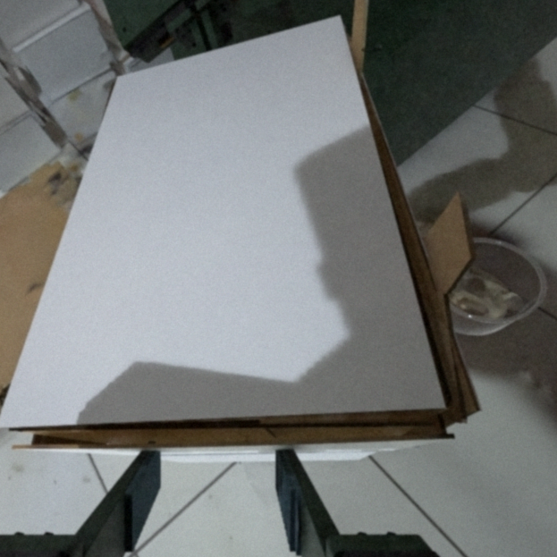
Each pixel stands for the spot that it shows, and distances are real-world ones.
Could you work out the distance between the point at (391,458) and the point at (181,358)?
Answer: Approx. 0.368 m
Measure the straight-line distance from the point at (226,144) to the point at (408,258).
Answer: Approx. 0.127 m
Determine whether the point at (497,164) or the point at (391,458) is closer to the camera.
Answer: The point at (391,458)
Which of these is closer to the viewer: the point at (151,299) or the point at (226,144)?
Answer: The point at (151,299)
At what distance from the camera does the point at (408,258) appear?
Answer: Approx. 0.153 m
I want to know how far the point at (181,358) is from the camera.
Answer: Approx. 0.127 m
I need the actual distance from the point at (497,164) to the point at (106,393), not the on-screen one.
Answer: Approx. 0.710 m
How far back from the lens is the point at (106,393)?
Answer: Approx. 0.121 m
